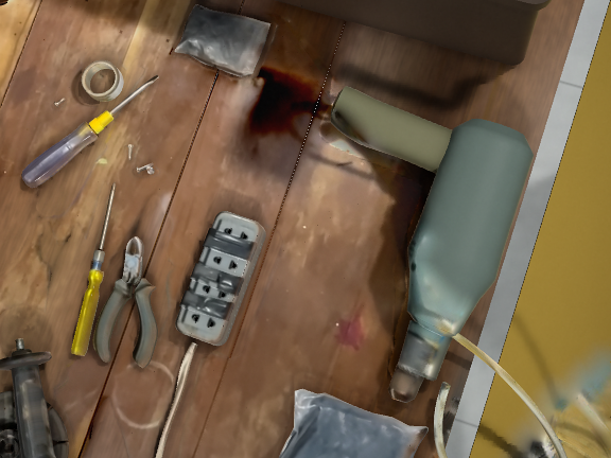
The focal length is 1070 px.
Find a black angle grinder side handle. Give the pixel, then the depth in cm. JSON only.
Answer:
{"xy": [39, 439], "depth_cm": 101.4}

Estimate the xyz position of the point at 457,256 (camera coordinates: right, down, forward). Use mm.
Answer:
(138, 25, 971)

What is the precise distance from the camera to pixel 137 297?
3.437 ft

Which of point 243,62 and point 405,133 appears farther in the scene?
point 243,62

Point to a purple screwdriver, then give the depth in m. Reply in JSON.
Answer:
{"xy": [40, 164], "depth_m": 1.081}

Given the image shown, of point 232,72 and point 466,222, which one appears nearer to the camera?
point 466,222

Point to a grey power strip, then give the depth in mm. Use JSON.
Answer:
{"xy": [231, 278], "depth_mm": 1027}

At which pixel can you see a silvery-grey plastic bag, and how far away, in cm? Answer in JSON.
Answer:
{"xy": [228, 34], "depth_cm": 109.1}

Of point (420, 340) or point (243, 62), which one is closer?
point (420, 340)

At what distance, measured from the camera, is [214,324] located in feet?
3.353

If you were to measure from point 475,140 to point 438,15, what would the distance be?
121mm

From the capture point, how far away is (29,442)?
1012mm

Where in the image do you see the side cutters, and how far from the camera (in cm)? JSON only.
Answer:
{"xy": [121, 285], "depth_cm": 105.1}

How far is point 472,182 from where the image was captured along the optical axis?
98.2cm

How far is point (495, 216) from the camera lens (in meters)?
0.978

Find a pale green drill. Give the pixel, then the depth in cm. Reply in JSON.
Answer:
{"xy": [450, 276], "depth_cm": 97.0}

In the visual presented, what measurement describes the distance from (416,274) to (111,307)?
301mm

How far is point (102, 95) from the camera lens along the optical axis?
1.090 meters

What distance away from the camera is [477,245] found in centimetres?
97.2

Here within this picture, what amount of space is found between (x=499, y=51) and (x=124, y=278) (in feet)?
1.399

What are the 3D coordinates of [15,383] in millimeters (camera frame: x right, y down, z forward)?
(-279, 148, 1025)

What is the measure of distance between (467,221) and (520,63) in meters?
0.189

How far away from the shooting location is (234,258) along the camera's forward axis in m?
1.032
